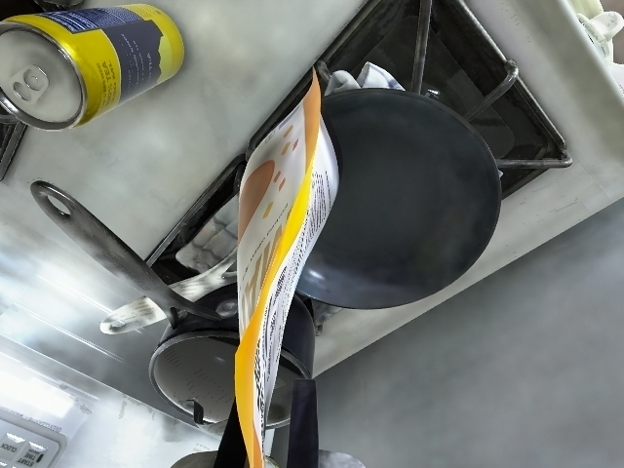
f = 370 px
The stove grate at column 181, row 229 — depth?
40.2cm
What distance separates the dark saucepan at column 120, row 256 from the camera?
25.7cm
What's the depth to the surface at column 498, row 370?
37.2cm
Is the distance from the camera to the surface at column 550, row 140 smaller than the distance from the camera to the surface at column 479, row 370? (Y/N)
Y
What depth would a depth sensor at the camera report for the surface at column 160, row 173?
38.1cm
